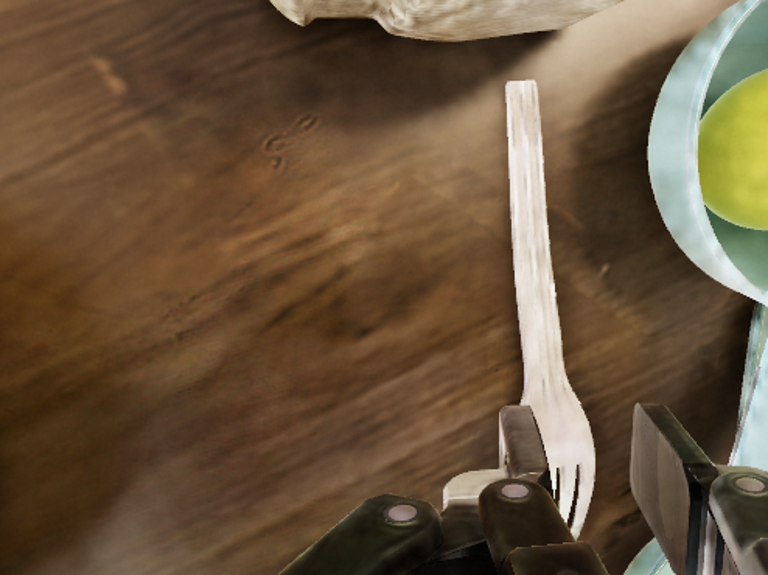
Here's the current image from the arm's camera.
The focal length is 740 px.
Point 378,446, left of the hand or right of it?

Left

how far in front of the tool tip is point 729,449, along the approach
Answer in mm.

Roughly 82 mm

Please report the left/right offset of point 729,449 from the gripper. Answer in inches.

2.8 in to the right

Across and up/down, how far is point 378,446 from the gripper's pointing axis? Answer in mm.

51 mm to the left; 29 mm down

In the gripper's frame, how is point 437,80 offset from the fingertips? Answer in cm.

3.1 cm to the left; 8.2 cm up; 7.5 cm forward

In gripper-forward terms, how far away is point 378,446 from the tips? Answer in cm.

Roughly 6.2 cm

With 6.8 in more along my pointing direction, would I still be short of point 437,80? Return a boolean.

False

